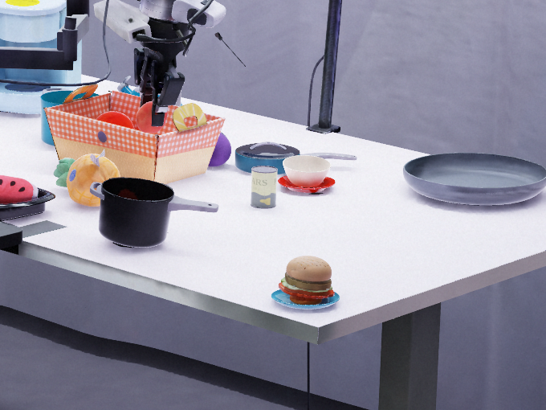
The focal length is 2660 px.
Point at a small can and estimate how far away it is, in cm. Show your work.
Position in the image: (268, 178)
Opposite edges: (263, 208), (264, 165)
Size in the image = sqrt((264 - 263)**2 + (208 - 165)**2) = 43 px
Actual size ~ 7.3 cm
Distance from the camera = focal length * actual size / size in the image = 2660 * 7.3 / 43 = 451.6 cm
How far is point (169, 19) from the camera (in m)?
4.098
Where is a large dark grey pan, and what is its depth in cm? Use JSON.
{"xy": [454, 185], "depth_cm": 451.8}
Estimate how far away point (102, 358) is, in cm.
598.8
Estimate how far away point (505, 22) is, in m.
5.151
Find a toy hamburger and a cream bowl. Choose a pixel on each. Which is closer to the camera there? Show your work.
Toy hamburger: at (302, 276), depth ~ 383.8 cm
Cream bowl: at (315, 173), depth ~ 446.7 cm
Compare the depths: 383.8 < 446.7
Closer: toy hamburger
